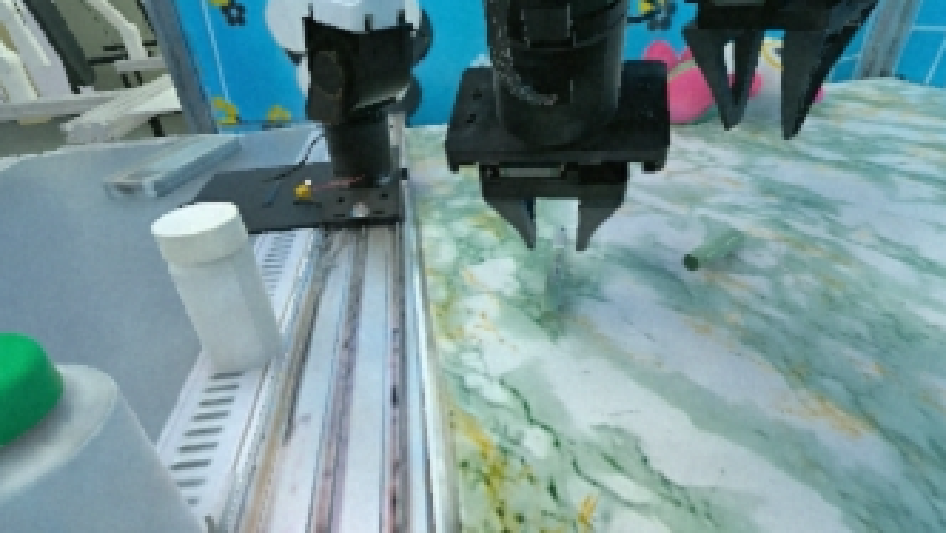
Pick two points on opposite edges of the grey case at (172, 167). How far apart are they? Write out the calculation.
True size ≈ 17.8 cm
Opposite edges: (109, 199), (239, 134)
Apparent size = √((239 − 109)² + (199 − 134)²) = 145 px
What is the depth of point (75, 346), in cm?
33.6
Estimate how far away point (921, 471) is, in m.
0.217
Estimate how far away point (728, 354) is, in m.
0.286
